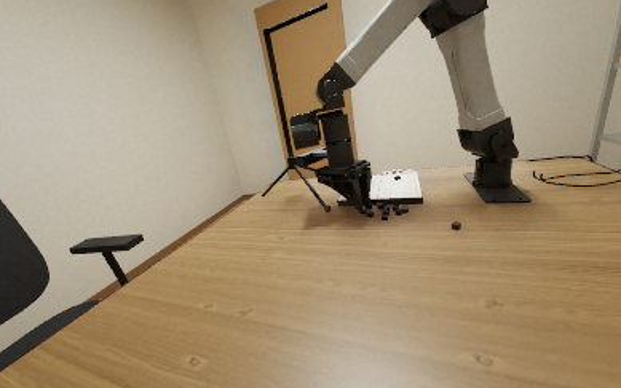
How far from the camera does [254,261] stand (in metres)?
0.429

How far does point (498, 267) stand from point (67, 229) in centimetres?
217.4

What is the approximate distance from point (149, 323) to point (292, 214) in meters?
0.361

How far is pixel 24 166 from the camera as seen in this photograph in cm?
128.7

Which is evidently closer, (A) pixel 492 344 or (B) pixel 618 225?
(A) pixel 492 344

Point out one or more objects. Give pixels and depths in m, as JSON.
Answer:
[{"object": "white go board", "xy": [379, 194], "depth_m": 0.597}]

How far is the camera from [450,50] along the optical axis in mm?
471

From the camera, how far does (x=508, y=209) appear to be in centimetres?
46.3

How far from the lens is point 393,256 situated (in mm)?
383

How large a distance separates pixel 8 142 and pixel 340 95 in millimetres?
1940

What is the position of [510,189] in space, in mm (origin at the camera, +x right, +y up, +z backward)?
(408, 8, -534)

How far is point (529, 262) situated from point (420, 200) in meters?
0.227

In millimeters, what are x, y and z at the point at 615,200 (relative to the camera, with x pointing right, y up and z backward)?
(500, -13, -440)

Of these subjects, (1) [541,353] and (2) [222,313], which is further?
(2) [222,313]

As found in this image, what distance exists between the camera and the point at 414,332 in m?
0.256

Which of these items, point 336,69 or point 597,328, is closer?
point 597,328

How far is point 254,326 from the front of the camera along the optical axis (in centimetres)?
29.0

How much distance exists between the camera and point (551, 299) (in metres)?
0.274
